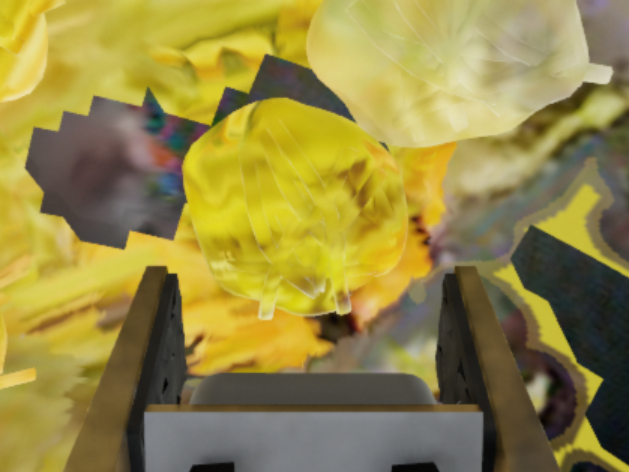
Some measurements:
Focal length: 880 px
Question: Along the viewing direction, how far away is point (383,361) in centimetres?
Answer: approximately 23.4cm

Question: What's the 3D distance point (497,259) to point (319,53) in centimetres?
Answer: approximately 7.2cm

Question: Distance of point (497,259) from the lens in centimetres?
Answer: approximately 22.1cm

Question: point (371,87) or point (149,311) nearer to camera
Answer: point (149,311)

